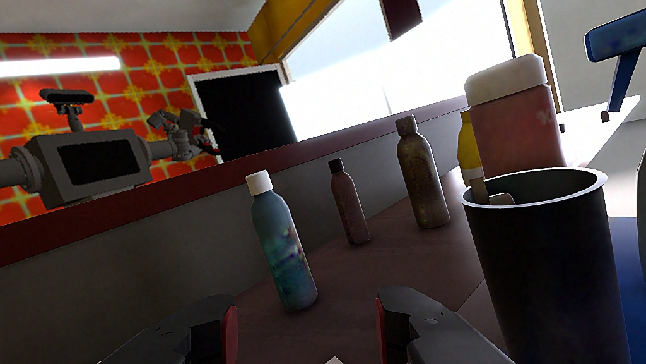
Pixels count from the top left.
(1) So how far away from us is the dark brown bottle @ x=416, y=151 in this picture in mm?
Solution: The camera sees the dark brown bottle @ x=416, y=151 at a depth of 411 millimeters.
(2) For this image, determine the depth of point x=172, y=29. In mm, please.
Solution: The z-distance from the camera to point x=172, y=29 is 407 millimeters.
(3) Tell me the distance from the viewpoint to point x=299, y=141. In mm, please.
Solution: Seen from the camera, point x=299, y=141 lies at a depth of 503 millimeters.
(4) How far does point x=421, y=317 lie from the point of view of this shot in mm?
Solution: The range from the camera to point x=421, y=317 is 138 millimeters.
